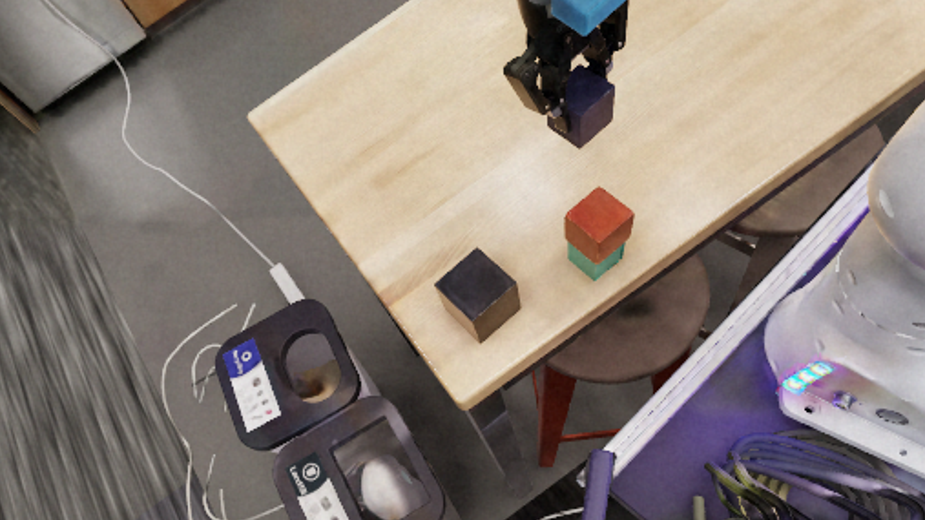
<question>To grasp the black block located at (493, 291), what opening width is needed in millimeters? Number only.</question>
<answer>93</answer>
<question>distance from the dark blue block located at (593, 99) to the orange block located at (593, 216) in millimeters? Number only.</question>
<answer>115</answer>
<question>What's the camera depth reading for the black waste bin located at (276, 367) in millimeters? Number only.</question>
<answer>1289</answer>
